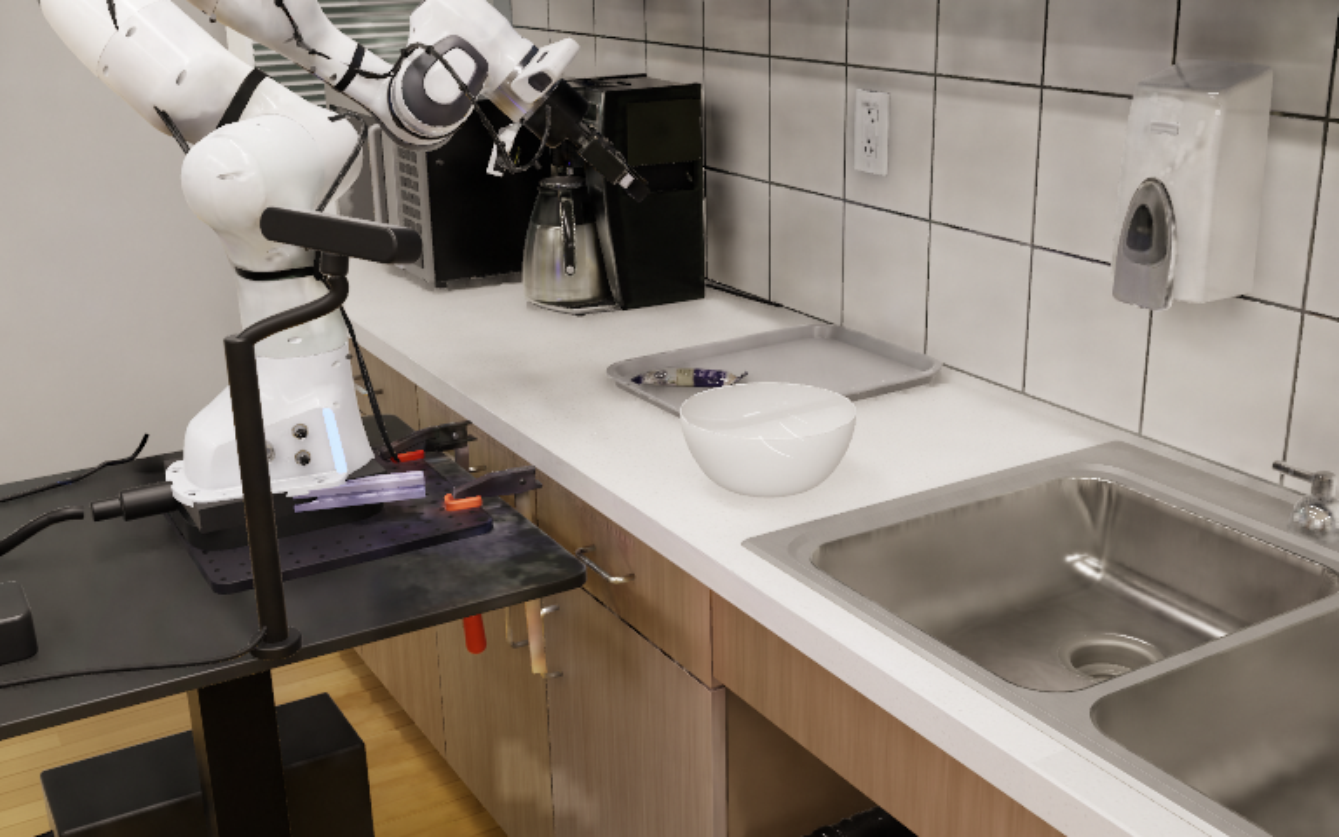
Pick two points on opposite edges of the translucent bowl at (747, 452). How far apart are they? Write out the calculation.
Physical size ≈ 18.0 cm
Edges: (685, 439), (850, 439)
Size in the image = 850 - 685 = 165 px
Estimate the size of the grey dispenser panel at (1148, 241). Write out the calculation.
Physical size ≈ 14.2 cm
Edges: (1140, 308), (1157, 178)
Size in the image = sqrt((1157 - 1140)^2 + (308 - 178)^2) = 131 px
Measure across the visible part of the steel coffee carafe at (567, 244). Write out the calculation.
Physical size ≈ 19.4 cm
Edges: (567, 188), (567, 306)
Size in the image = 306 - 188 = 118 px
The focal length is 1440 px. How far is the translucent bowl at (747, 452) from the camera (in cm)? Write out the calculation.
Depth = focal length * physical size / size in the image = 1440 * 18.0 / 165 = 157.1 cm
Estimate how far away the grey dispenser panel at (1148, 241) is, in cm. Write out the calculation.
Depth = focal length * physical size / size in the image = 1440 * 14.2 / 131 = 156.1 cm
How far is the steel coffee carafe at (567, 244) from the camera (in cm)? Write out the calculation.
Depth = focal length * physical size / size in the image = 1440 * 19.4 / 118 = 236.7 cm
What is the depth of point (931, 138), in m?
2.00
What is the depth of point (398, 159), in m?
2.54
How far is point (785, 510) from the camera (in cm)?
157.5
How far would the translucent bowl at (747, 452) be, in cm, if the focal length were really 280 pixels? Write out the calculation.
Depth = focal length * physical size / size in the image = 280 * 18.0 / 165 = 30.5 cm
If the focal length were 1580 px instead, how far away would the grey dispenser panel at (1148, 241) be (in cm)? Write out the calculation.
Depth = focal length * physical size / size in the image = 1580 * 14.2 / 131 = 171.3 cm
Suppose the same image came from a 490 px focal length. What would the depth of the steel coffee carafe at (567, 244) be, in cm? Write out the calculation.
Depth = focal length * physical size / size in the image = 490 * 19.4 / 118 = 80.6 cm
